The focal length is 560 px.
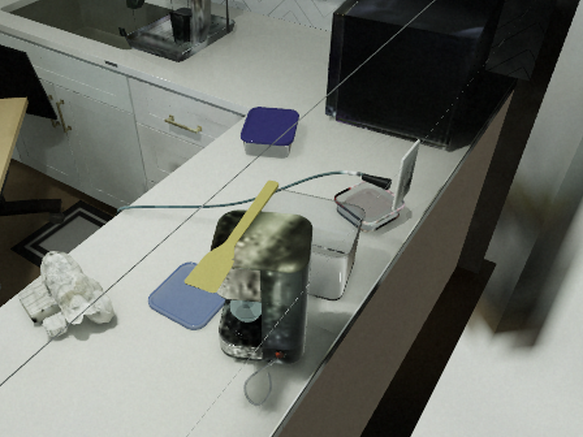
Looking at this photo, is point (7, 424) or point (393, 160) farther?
point (393, 160)

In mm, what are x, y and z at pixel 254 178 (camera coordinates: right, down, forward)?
(-100, -105, 1509)

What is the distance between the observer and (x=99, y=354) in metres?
1.072

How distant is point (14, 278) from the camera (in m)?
2.427

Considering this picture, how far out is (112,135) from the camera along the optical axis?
2301mm

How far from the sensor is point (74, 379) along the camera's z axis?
3.372 feet

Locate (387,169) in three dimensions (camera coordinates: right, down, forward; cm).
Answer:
(25.7, -13.1, 155.2)

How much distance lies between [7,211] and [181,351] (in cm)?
189.2

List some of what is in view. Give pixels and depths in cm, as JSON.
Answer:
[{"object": "lunch box", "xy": [277, 151], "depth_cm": 155.9}, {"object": "yellow spatula", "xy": [208, 281], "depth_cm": 87.4}, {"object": "crumpled cloth", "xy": [55, 267], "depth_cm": 111.6}]

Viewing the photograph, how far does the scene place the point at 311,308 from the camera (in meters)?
1.176

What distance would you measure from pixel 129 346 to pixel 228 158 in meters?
0.663

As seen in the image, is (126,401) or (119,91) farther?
(119,91)

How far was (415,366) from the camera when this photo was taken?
2.156 m

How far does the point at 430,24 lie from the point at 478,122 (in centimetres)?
39.7

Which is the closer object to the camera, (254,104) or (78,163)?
(254,104)

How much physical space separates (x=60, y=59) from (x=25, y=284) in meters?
0.977

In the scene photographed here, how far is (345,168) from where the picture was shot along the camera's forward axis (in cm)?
155.3

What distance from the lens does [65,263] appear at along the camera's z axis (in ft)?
3.669
